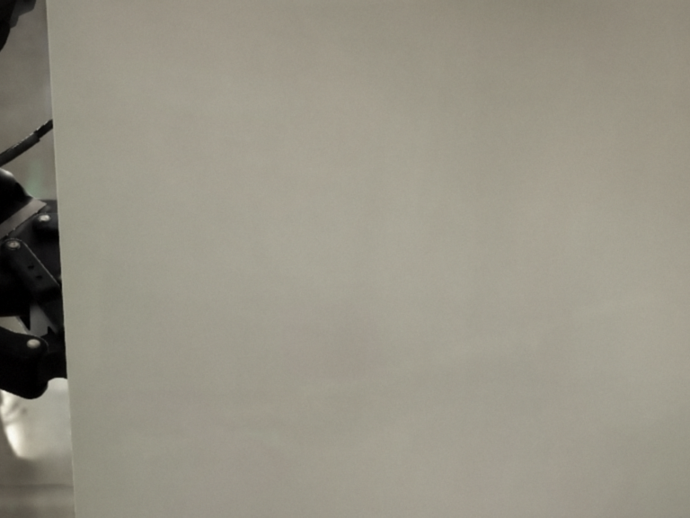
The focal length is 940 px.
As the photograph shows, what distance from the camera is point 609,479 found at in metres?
0.365

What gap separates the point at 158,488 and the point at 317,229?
0.137 metres

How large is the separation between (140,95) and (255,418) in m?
0.132

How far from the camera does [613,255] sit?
301 mm

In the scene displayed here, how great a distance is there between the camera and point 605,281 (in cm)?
30.8

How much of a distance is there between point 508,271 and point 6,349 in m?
0.215

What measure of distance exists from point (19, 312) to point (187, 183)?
7.48 inches

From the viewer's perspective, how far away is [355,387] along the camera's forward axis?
33.4 cm

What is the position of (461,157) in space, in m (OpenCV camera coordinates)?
(0.035, -0.030, 0.280)

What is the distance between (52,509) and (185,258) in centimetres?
98.2

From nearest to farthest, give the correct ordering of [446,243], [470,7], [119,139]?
[470,7], [119,139], [446,243]

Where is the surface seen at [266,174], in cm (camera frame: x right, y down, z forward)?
(-2.4, -2.5, 28.2)

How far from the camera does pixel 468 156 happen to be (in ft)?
0.917

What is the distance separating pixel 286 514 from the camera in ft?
1.229

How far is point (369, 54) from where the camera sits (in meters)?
0.260

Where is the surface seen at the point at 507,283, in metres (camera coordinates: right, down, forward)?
(0.053, 0.008, 0.308)

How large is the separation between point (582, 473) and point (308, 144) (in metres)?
0.177

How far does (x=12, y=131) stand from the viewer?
2.837ft

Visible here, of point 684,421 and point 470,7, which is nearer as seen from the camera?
point 470,7

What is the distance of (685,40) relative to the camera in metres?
0.259

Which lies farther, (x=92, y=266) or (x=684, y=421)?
(x=684, y=421)

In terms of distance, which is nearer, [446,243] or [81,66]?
[81,66]

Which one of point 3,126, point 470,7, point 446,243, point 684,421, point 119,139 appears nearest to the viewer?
point 470,7
